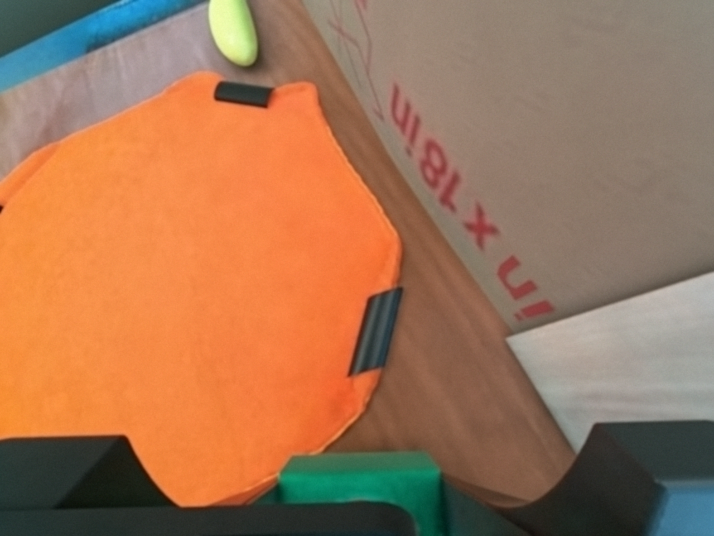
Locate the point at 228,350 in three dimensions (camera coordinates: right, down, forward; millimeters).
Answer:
(-79, 51, 197)

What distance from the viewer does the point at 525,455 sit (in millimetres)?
169

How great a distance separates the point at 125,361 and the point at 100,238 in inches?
3.65

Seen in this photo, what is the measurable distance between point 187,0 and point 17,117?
183mm

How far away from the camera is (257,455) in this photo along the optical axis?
17.9 centimetres

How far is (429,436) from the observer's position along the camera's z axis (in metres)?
0.176

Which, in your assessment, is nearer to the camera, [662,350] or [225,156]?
[662,350]

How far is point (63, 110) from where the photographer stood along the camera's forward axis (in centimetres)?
27.3

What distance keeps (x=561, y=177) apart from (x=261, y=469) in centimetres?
19.9

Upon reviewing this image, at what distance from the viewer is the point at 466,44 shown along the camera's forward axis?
123 mm

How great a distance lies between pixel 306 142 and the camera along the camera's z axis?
0.236 meters

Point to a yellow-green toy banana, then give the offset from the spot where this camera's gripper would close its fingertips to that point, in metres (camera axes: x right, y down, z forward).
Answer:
(232, 22), offset (-0.093, -0.274, 0.099)

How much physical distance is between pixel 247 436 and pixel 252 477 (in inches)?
0.80

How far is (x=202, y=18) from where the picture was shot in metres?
0.289

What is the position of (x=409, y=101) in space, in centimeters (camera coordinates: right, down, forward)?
(2.9, -9.1, 17.5)

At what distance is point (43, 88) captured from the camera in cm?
28.3

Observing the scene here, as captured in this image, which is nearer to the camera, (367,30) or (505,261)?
(505,261)

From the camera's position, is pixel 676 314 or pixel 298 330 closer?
pixel 676 314
